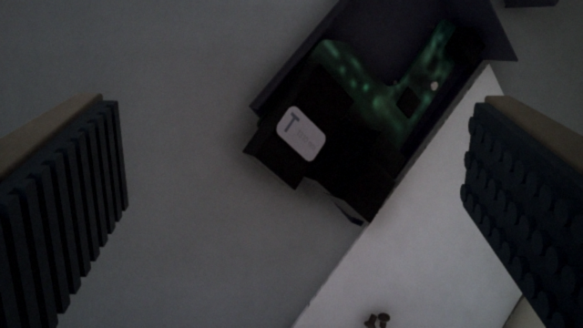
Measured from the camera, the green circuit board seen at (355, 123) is 22 cm away.
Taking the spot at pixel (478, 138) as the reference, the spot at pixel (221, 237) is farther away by 11 cm.
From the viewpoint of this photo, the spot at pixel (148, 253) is 19 cm away.
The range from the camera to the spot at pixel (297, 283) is 22 cm.
